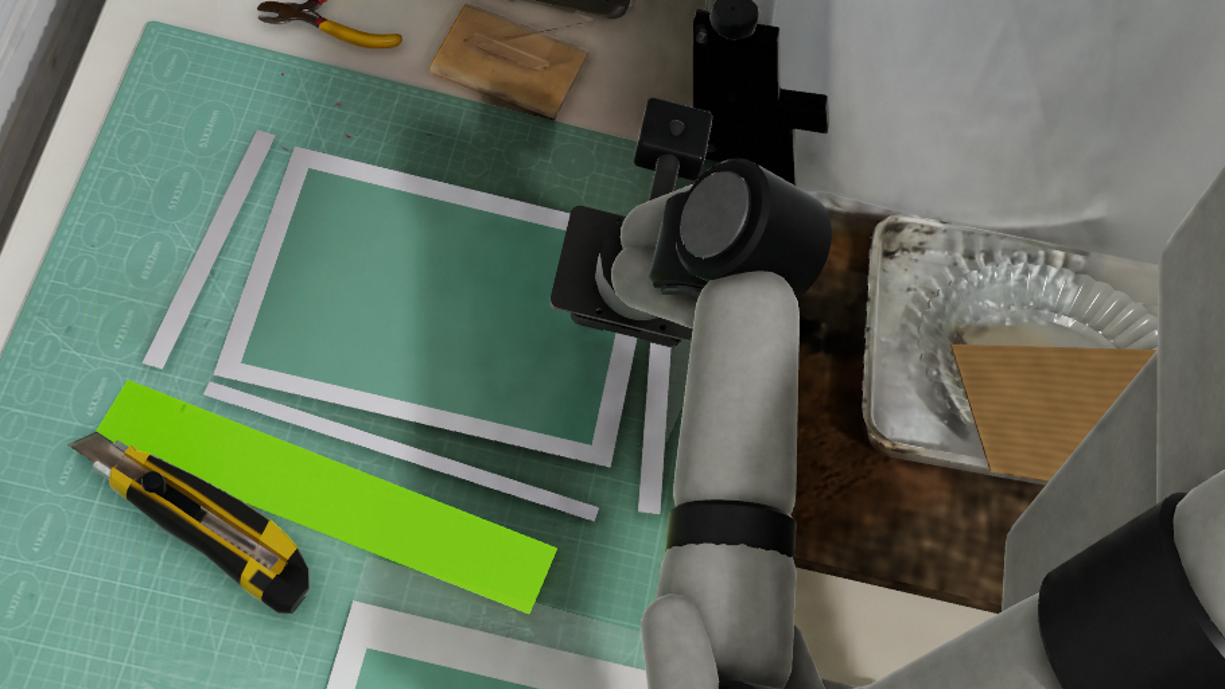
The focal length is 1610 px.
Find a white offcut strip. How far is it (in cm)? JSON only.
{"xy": [512, 485], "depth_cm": 105.9}
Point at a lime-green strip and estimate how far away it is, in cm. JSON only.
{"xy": [276, 481], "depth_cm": 103.1}
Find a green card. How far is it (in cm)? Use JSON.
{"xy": [321, 298], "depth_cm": 110.0}
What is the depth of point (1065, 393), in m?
1.741
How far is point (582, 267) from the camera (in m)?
0.986
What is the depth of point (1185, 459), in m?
0.714
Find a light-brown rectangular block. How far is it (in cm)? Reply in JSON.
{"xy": [547, 61], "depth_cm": 122.6}
